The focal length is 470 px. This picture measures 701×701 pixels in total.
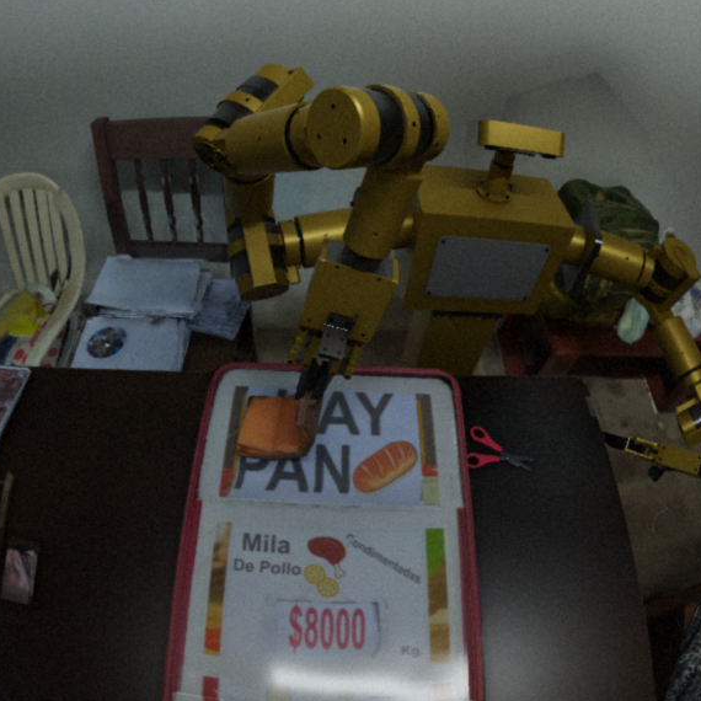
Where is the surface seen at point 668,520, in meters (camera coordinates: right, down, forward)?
(1.248, 0.666, 1.468)

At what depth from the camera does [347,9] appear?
938 millimetres

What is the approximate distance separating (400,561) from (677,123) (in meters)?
1.503

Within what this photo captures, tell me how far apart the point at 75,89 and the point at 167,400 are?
964 millimetres

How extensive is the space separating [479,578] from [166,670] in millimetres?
488

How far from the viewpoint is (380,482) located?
0.730 m

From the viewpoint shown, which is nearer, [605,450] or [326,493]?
[326,493]

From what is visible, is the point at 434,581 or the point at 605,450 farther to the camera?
the point at 605,450

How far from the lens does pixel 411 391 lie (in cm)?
84.5

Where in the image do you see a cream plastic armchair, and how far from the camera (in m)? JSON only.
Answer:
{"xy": [71, 308], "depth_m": 1.126}

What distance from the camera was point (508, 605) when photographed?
62.9 centimetres

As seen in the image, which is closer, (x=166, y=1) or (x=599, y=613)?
(x=599, y=613)

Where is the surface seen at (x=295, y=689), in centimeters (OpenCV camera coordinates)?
(-7.4, 46.7, 52.8)

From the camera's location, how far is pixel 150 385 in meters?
0.825

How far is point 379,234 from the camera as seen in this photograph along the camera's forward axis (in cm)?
42.0

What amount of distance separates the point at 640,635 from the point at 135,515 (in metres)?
0.867

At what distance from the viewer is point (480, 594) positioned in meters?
0.640

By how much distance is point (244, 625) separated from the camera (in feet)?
1.903
